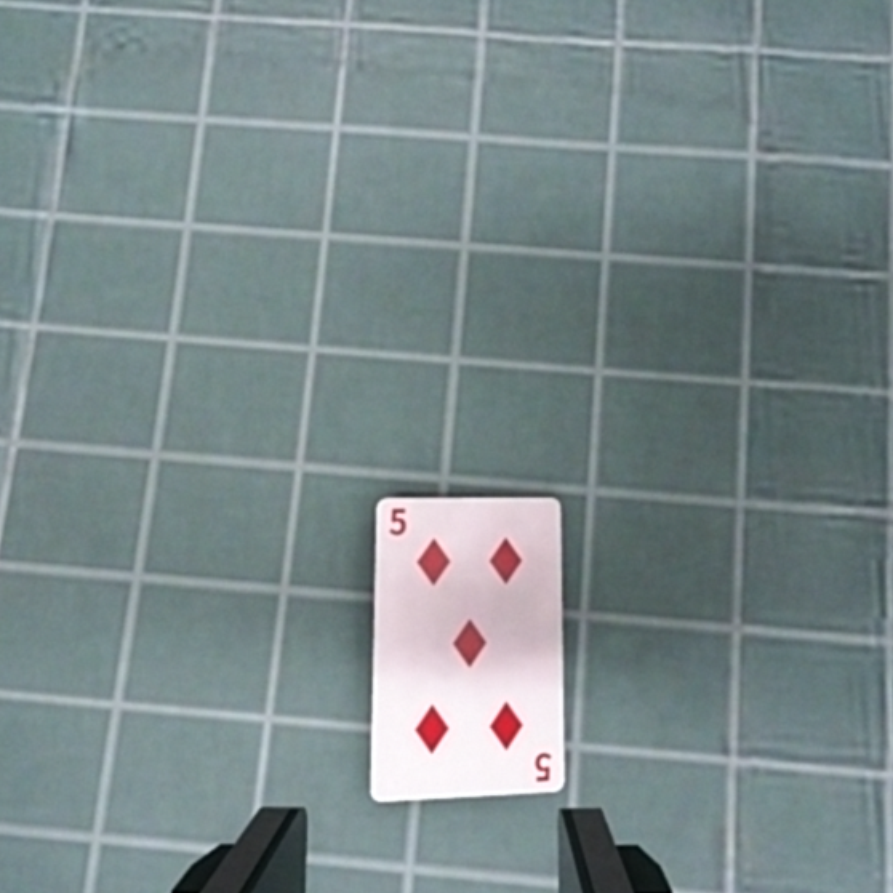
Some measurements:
The side offset from the fingertips to the playing card @ <471, 711> works out to 0.5 cm right.
The side offset from the fingertips to the point at <143, 341> works out to 10.4 cm left.
Viewed through the wrist-mounted camera, the point at <143, 341> is displaced vertically from the gripper's boresight by 10.8 cm up.
The fingertips would draw level with the playing card @ <471, 711> after a forward move of 8.3 cm.
